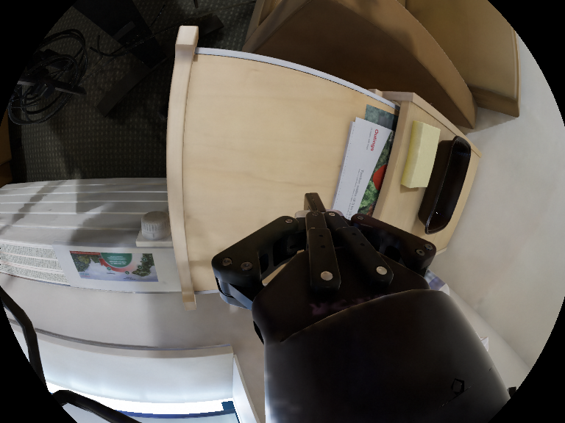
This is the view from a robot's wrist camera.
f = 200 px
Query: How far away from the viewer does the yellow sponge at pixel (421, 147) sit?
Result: Approximately 10.2 inches
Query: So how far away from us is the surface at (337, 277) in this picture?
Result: Approximately 2.9 inches
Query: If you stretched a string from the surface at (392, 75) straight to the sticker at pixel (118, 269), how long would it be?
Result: Approximately 30.2 inches
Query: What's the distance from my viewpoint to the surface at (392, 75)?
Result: Approximately 14.8 inches
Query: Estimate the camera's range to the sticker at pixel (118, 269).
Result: Approximately 12.1 inches
